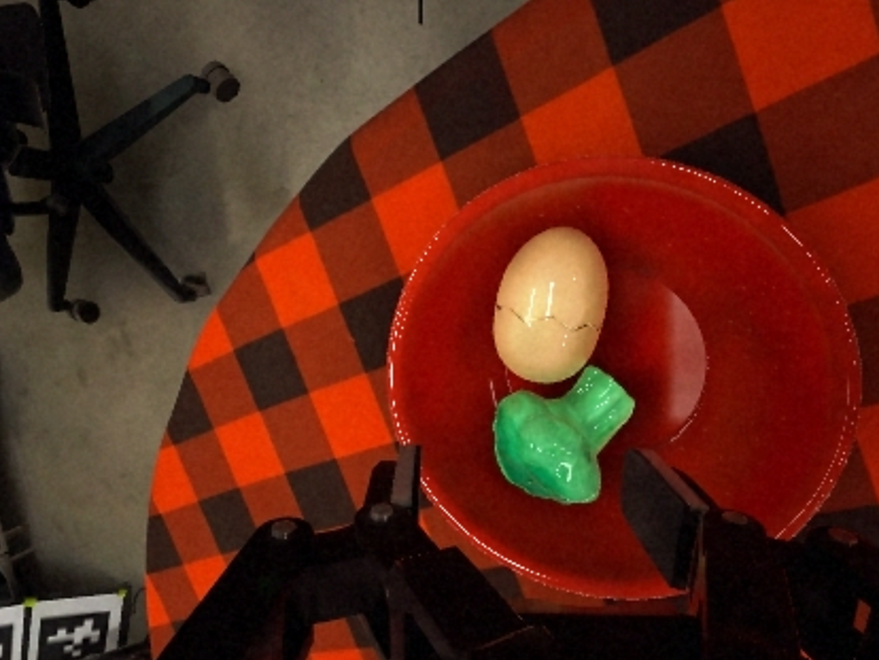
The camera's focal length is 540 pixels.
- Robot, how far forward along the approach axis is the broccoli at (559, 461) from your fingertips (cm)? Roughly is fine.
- 4cm
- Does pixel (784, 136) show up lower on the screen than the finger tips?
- no
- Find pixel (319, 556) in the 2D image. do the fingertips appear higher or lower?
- higher
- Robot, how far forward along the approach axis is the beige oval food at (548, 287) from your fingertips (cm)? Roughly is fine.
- 5cm
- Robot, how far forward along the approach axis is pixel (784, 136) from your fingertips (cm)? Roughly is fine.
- 6cm
